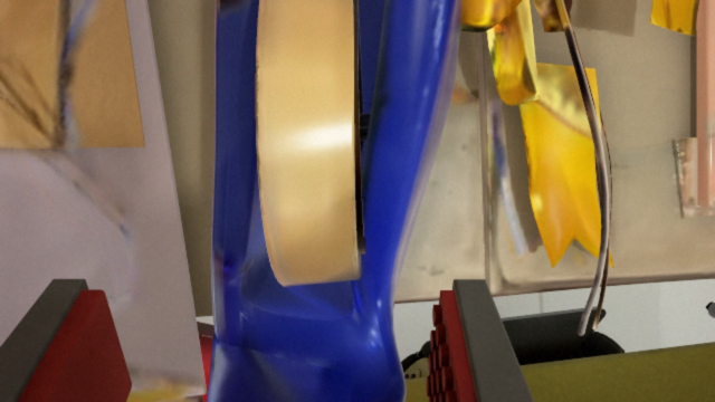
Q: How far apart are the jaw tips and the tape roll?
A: ~54 millimetres.
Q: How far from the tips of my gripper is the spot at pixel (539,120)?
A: ~173 millimetres.
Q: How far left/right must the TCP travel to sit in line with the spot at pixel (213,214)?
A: Left: 31 millimetres.
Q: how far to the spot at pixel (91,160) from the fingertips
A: ~186 millimetres.
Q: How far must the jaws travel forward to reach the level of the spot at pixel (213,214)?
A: ~87 millimetres.
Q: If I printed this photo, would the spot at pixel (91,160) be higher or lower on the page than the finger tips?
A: Higher.
